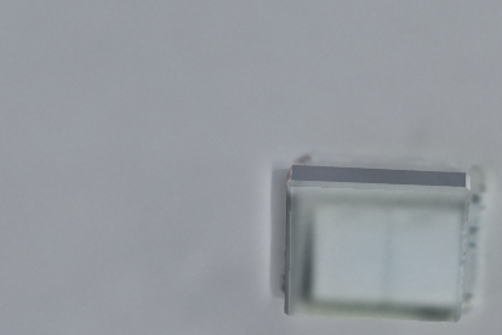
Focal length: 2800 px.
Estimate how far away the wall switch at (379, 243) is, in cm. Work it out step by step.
Real size: about 8.3 cm
Edges: (286, 240), (465, 247)
Apparent size = sqrt((465 - 286)^2 + (247 - 240)^2) = 179 px
Distance from the camera = focal length * real size / apparent size = 2800 * 8.3 / 179 = 129.8 cm
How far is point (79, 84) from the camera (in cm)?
126.4
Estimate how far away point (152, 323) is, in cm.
135.8
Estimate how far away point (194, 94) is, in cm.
126.4
